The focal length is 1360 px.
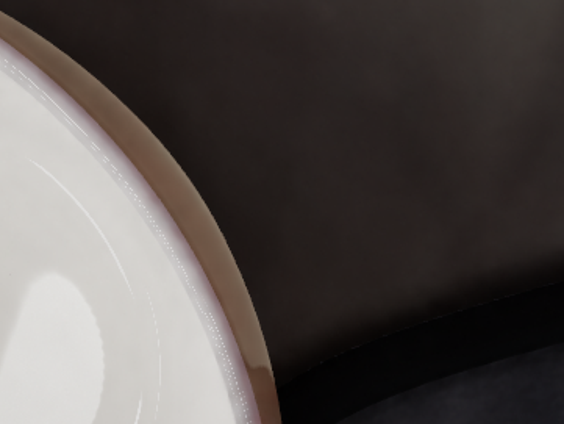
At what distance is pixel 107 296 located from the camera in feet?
0.626

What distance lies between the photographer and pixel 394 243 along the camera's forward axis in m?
0.191

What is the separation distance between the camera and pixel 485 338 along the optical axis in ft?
0.608

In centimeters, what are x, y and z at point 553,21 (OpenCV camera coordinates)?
(3.6, -2.5, 18.1)

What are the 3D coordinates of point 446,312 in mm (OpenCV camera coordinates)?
(23, 14, 191)

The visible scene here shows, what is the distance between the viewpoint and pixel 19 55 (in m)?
0.126

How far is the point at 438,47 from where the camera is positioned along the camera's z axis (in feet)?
0.605

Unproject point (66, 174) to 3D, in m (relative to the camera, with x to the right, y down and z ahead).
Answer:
(-0.030, -0.005, 0.187)

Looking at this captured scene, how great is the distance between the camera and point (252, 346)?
0.439ft

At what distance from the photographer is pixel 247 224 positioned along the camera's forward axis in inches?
7.64

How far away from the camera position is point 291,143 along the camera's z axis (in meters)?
0.191

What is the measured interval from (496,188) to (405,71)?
0.020 meters

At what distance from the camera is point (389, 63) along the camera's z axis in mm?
186
